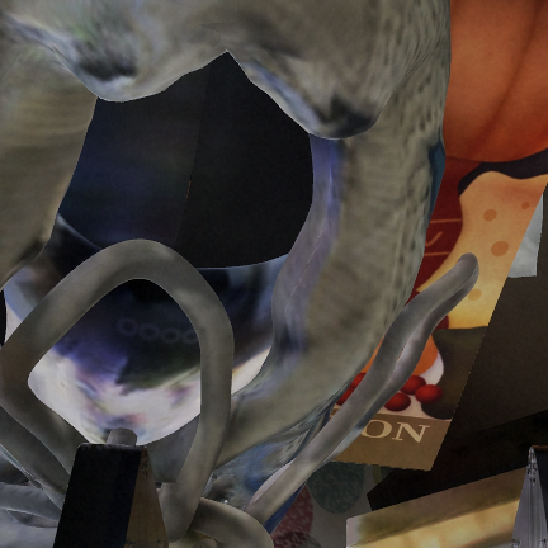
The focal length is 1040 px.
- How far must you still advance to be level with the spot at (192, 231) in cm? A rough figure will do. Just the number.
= 11
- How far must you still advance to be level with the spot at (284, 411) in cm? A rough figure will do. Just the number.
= 4
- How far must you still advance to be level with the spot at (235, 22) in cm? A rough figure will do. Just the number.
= 3
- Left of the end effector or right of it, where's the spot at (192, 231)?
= left
